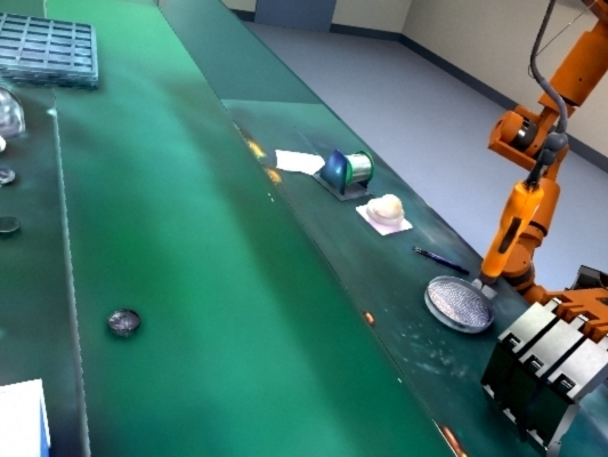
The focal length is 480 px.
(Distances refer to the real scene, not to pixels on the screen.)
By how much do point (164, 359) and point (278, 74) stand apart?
44.97 inches

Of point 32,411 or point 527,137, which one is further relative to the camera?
point 527,137

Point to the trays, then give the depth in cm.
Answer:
(16, 41), 116.9 cm

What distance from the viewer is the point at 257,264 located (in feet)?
2.49

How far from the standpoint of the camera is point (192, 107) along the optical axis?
46.11 inches

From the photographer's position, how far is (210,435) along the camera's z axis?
0.52 metres

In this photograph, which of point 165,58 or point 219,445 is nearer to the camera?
point 219,445

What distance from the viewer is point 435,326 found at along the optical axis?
0.73 m

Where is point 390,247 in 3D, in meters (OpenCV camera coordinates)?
(0.161, 0.035, 0.880)

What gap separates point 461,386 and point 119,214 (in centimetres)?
58.6

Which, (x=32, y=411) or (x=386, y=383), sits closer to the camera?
(x=32, y=411)

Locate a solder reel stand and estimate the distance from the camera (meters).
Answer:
[359, 167], 0.979 meters

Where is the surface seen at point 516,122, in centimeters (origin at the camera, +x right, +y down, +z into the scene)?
(44.4, -22.1, 99.0)

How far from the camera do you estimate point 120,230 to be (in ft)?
2.46

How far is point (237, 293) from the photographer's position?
2.287 ft

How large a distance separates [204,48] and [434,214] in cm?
98.2

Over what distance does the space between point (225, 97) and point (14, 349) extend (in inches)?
34.62

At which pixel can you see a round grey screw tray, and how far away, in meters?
(473, 306), 0.783 meters

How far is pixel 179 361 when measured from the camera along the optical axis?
1.906ft

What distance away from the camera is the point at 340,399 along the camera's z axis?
59.0cm
